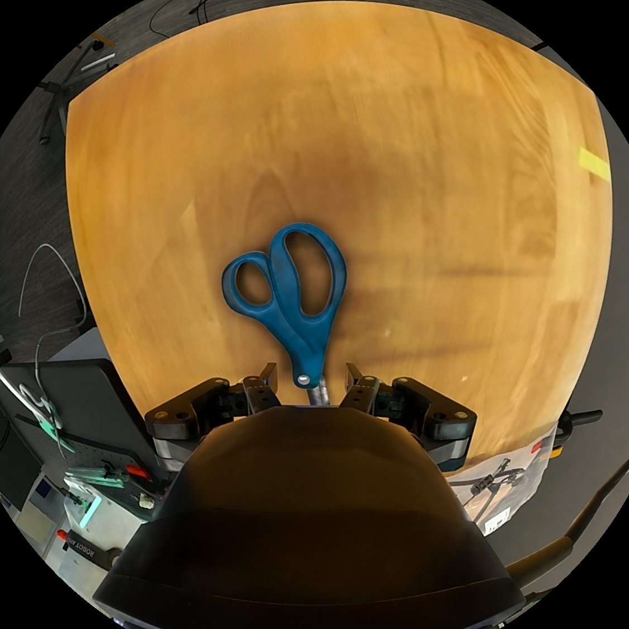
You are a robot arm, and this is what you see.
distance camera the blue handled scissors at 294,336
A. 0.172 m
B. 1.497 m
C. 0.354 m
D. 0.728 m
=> A.
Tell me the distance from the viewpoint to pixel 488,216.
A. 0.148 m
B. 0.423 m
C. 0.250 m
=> A.
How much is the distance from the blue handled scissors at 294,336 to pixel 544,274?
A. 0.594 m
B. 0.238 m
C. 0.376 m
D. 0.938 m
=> B.
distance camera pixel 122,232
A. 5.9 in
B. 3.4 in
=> A.
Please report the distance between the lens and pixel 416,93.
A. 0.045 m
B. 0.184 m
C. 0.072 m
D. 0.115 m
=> D.
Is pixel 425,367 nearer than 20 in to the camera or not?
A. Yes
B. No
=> A.
